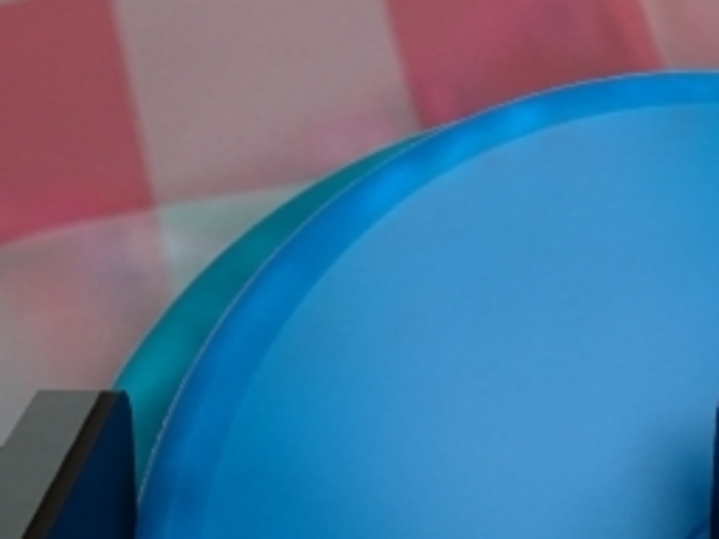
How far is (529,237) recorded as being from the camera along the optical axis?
17.1 cm

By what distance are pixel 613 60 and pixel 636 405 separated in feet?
0.214

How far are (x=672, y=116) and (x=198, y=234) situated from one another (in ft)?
0.186

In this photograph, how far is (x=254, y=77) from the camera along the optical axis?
21.7 cm

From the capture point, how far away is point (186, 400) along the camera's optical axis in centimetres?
16.5

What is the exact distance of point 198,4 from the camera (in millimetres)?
221

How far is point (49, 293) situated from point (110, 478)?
5.7 centimetres

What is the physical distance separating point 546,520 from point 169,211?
0.067 metres

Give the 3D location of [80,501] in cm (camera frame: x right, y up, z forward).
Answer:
(-2.0, -1.7, 13.9)

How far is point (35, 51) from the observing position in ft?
0.713

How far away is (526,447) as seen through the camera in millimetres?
162

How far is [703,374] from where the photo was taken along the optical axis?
165 millimetres

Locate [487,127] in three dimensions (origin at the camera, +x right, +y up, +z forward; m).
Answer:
(0.012, 0.013, 0.177)

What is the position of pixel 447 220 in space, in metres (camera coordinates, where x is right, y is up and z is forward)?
(0.008, 0.004, 0.172)

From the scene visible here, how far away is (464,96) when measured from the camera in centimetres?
21.6

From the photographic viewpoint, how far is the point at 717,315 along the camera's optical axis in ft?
0.551
